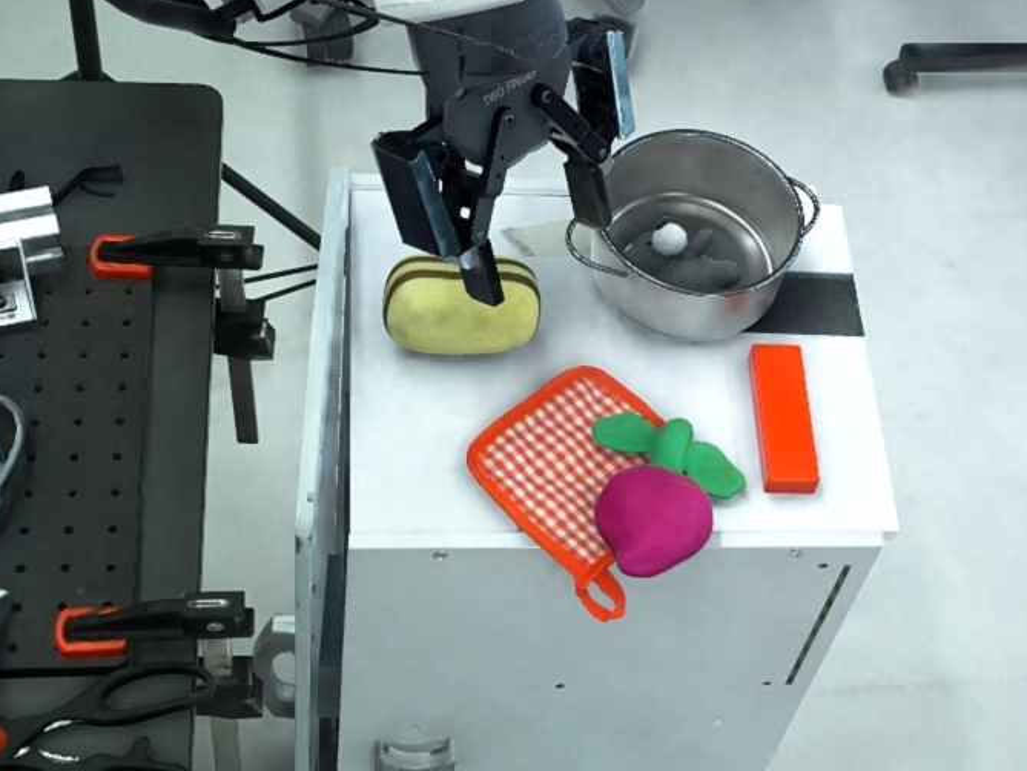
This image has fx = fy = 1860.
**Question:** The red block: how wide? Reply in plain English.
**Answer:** A gripper closing on the red block needs an opening of about 3.1 cm.

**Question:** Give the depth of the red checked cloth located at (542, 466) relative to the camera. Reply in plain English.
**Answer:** Looking through the camera, the red checked cloth located at (542, 466) is about 100.9 cm away.

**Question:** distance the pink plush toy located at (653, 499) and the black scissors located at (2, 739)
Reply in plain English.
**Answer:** The real-world distance between the pink plush toy located at (653, 499) and the black scissors located at (2, 739) is approximately 37.7 cm.

